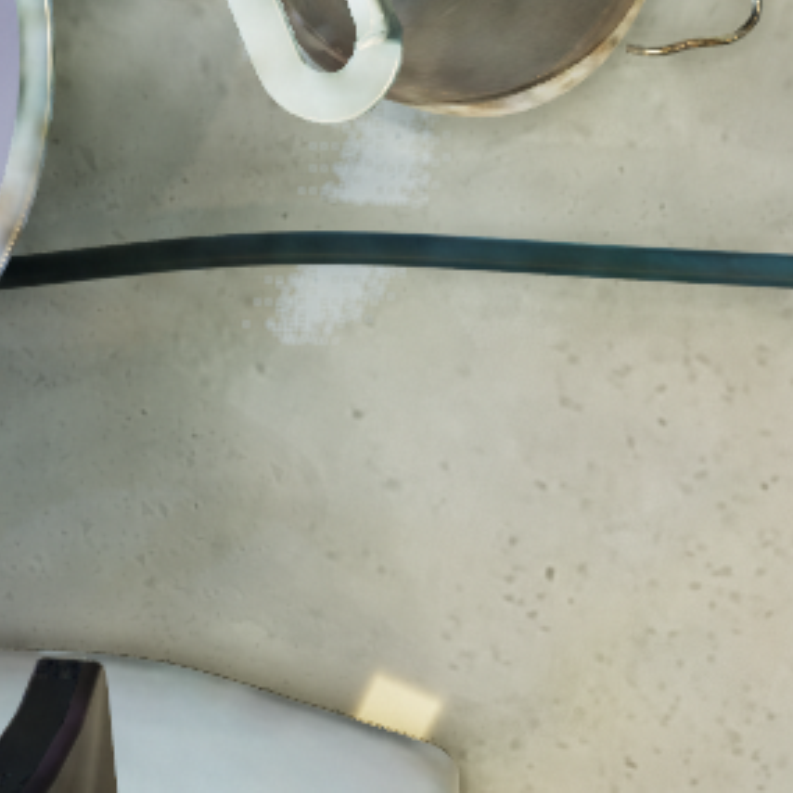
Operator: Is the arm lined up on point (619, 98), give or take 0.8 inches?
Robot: no
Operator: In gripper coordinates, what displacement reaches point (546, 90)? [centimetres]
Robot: 1.1 centimetres right / 3.9 centimetres up / 22.1 centimetres forward
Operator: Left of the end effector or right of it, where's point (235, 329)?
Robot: left
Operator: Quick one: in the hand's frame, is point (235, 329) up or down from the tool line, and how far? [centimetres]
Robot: 2.6 centimetres down
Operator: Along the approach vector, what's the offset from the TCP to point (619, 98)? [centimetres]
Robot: 22.4 centimetres
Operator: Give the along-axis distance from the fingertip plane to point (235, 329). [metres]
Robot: 0.236 metres
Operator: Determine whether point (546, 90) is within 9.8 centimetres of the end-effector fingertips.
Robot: no
